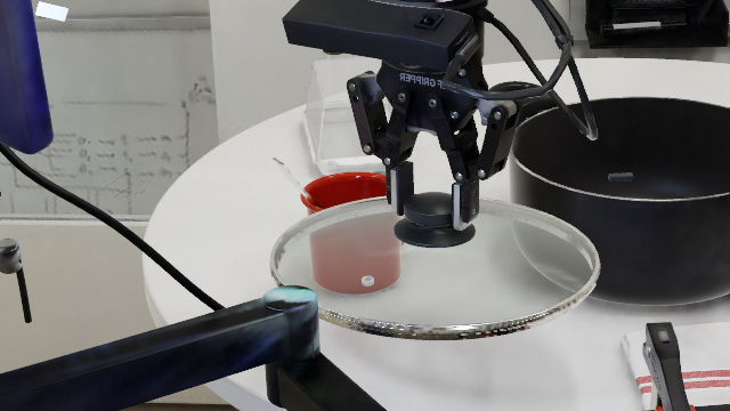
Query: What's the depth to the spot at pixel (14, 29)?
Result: ~0.67 m
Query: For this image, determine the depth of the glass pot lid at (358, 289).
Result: ~1.17 m
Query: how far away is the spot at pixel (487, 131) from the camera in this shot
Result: ~1.16 m
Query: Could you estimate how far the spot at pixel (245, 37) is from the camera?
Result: ~2.43 m
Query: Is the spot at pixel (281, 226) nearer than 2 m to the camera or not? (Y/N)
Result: Y
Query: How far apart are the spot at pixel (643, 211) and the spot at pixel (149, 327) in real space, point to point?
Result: ~1.44 m
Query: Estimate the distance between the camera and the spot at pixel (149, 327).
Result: ~2.64 m
